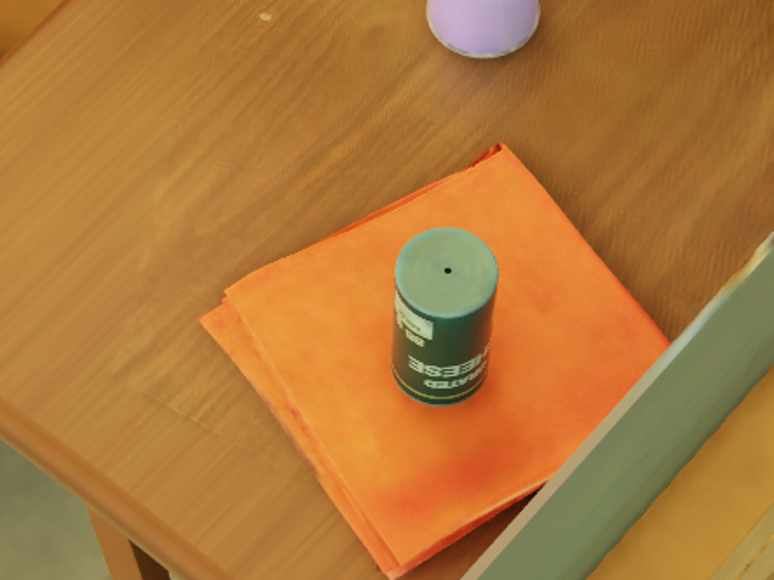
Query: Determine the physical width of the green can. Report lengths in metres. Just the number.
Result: 0.04
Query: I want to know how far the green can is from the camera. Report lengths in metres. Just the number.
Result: 1.22
